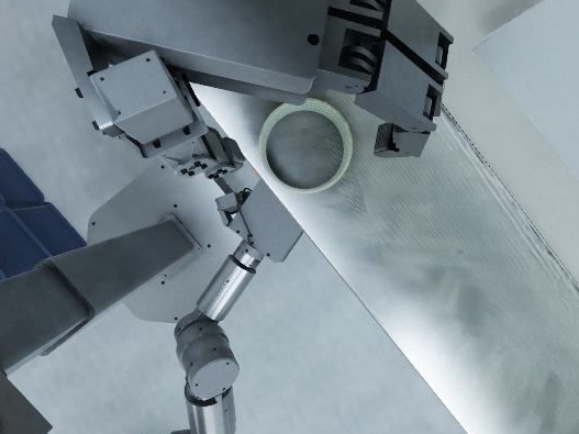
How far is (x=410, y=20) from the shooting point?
171mm

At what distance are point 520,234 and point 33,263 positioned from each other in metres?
1.624

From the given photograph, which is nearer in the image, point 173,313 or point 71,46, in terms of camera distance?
point 71,46

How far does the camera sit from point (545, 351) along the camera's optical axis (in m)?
0.362

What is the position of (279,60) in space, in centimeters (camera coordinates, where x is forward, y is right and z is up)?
(14.9, -0.4, 6.6)

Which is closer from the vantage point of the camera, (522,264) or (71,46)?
(71,46)

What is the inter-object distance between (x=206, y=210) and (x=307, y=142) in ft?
3.270

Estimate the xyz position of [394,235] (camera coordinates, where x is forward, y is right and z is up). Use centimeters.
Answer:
(35.3, 10.7, -1.9)

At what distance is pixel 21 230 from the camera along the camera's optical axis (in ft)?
4.826

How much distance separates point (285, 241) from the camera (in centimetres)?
51.4

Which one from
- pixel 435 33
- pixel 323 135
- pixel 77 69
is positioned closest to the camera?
pixel 77 69

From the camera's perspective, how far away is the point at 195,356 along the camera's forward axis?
477 mm

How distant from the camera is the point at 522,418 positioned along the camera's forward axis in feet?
1.217

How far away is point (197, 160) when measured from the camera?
19.5 centimetres

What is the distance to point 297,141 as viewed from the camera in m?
0.346

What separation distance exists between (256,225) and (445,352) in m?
0.297

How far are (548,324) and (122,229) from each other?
128.9 centimetres
